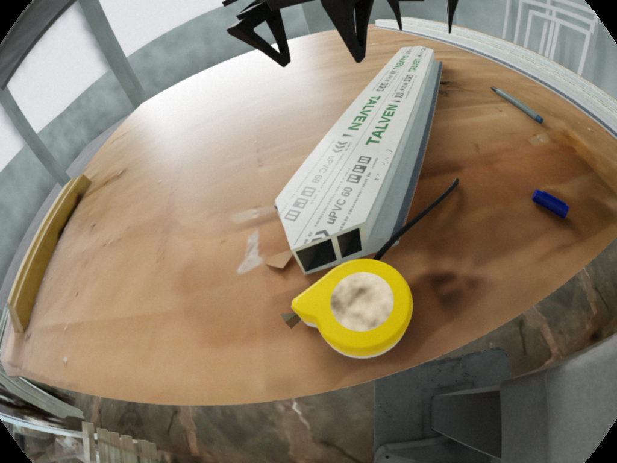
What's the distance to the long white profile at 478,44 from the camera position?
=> 466 millimeters
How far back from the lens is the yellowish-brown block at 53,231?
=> 377 millimeters
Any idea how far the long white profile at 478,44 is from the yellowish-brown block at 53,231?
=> 1258 millimeters
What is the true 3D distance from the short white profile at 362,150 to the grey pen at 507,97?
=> 340 millimeters
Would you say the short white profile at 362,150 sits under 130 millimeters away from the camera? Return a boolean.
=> false
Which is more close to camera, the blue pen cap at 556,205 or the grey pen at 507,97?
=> the blue pen cap
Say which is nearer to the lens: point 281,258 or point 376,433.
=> point 281,258
